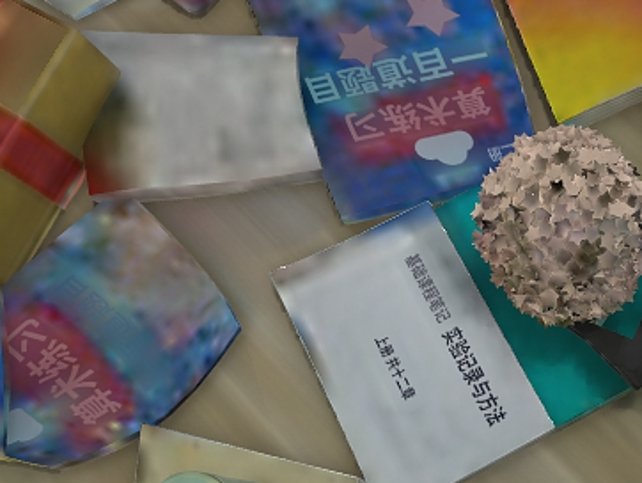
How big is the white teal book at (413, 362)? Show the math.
Physical span ≈ 20.5 cm
Edges: (351, 238), (471, 478)
Apparent span = √((471 − 351)² + (478 − 238)²) = 268 px
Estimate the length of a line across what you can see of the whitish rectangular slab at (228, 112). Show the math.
Physical span ≈ 17.8 cm
Edges: (97, 116), (304, 110)
Apparent span = √((304 − 97)² + (116 − 110)²) = 207 px
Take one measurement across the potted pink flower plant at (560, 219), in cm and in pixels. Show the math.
Physical span ≈ 12.2 cm
Edges: (503, 157), (633, 297)
Apparent span = √((633 − 503)² + (297 − 157)²) = 191 px
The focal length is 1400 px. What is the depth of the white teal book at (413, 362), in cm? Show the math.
Depth = focal length × physical span ÷ apparent span = 1400 × 20.5 ÷ 268 = 107.1 cm
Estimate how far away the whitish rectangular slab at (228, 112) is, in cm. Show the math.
Depth = focal length × physical span ÷ apparent span = 1400 × 17.8 ÷ 207 = 120.4 cm
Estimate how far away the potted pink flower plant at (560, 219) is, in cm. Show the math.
Depth = focal length × physical span ÷ apparent span = 1400 × 12.2 ÷ 191 = 89.4 cm
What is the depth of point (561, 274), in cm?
87.5
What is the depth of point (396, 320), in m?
1.056
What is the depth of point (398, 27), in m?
1.120
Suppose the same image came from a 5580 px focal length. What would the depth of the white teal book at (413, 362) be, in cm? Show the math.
Depth = focal length × physical span ÷ apparent span = 5580 × 20.5 ÷ 268 = 426.8 cm
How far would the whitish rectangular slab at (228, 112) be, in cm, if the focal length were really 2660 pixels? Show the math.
Depth = focal length × physical span ÷ apparent span = 2660 × 17.8 ÷ 207 = 228.7 cm
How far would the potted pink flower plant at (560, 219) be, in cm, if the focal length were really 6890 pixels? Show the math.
Depth = focal length × physical span ÷ apparent span = 6890 × 12.2 ÷ 191 = 440.1 cm
